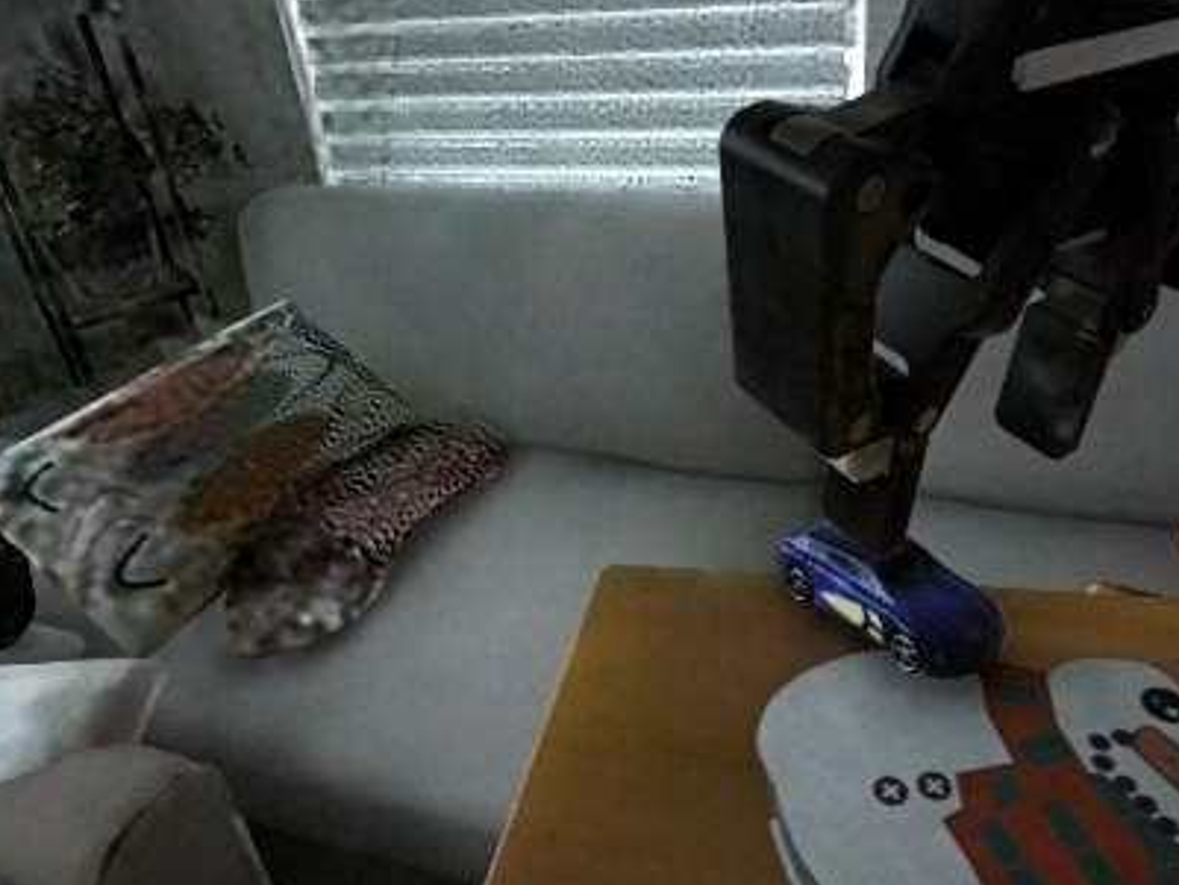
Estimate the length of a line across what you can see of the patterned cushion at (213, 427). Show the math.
True size ~ 44.7 cm
Endpoints: (44, 576), (323, 332)
Size in the image = sqrt((323 - 44)**2 + (576 - 332)**2) = 371 px
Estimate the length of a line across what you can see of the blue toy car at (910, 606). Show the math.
True size ~ 6.8 cm
Endpoints: (793, 529), (994, 661)
Size in the image = sqrt((994 - 793)**2 + (661 - 529)**2) = 240 px
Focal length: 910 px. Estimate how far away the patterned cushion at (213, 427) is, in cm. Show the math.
Distance = focal length * true size / size in the image = 910 * 44.7 / 371 = 109.6 cm
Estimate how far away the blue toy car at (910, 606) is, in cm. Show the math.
Distance = focal length * true size / size in the image = 910 * 6.8 / 240 = 25.8 cm
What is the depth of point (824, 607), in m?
0.268
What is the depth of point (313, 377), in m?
1.214
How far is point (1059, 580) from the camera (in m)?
1.019
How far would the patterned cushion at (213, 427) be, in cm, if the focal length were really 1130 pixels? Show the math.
Distance = focal length * true size / size in the image = 1130 * 44.7 / 371 = 136.1 cm
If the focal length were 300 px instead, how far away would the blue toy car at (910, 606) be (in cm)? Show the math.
Distance = focal length * true size / size in the image = 300 * 6.8 / 240 = 8.5 cm
